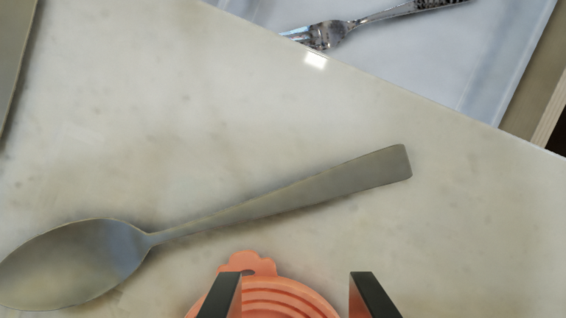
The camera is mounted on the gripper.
the silver fork located at [331, 28] depth from viewpoint - 0.317 meters
dist the spoon located at [80, 265] to the spot at [4, 29] - 0.118 meters
the spot at [93, 268] z-depth - 0.172 meters
